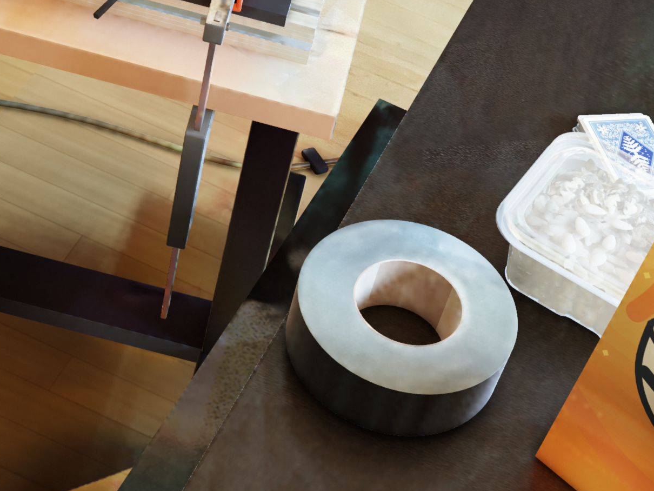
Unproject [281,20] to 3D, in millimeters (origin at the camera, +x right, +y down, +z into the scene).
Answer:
(-35, -172, 1101)

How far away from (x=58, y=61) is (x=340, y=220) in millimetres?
474

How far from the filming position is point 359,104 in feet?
7.569

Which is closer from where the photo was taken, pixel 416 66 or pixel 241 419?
pixel 241 419

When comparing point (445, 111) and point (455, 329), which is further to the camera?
point (445, 111)

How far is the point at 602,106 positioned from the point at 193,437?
0.465 metres

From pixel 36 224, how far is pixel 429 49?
0.789m

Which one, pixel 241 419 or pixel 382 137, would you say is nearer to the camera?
pixel 241 419

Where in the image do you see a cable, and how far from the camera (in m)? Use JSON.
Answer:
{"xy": [127, 132], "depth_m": 2.146}

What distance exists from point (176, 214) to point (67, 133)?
101.4 cm

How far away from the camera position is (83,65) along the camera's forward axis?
110.1cm

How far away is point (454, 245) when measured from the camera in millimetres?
1021

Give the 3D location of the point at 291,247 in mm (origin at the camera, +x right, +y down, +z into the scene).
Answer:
(-37, 2, 1465)

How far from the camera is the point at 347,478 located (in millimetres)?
930

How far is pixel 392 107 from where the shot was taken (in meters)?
1.642

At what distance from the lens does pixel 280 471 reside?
923mm

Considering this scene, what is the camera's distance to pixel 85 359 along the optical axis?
6.111 feet

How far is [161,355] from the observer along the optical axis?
6.208 feet
